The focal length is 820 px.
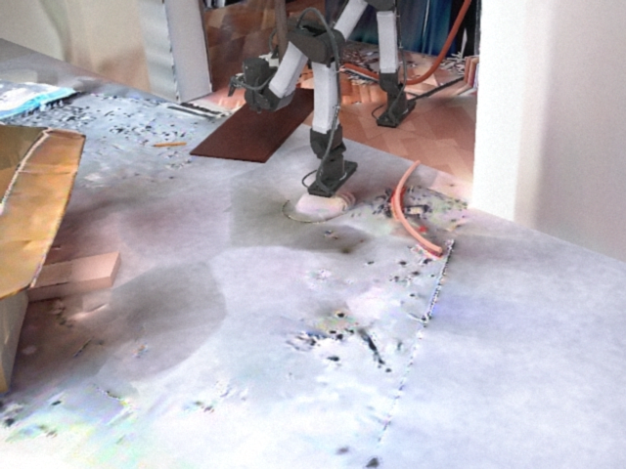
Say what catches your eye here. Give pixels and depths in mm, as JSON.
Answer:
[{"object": "white-blue sheet", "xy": [40, 94], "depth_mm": 2907}, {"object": "pale rectangular block", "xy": [100, 270], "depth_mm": 1886}]

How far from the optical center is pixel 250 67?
2.25m

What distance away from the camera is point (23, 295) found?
180.1 centimetres

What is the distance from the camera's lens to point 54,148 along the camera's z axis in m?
1.96

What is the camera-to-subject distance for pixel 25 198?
1706 mm

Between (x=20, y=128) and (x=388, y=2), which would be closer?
(x=20, y=128)

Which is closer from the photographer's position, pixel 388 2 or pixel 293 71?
pixel 293 71

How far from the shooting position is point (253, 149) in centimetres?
248.4

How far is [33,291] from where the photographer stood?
6.018 feet

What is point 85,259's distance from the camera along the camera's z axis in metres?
1.93

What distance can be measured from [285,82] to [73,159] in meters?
0.60

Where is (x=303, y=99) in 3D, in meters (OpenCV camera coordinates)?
(-0.032, -0.469, 2.824)

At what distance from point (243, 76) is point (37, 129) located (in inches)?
24.27

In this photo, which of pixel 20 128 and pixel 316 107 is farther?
pixel 316 107

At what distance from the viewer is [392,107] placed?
2.54 metres

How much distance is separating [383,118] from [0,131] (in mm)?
1143

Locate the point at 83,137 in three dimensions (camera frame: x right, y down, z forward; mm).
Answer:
(-581, -247, 2067)

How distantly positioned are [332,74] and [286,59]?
14.2 cm
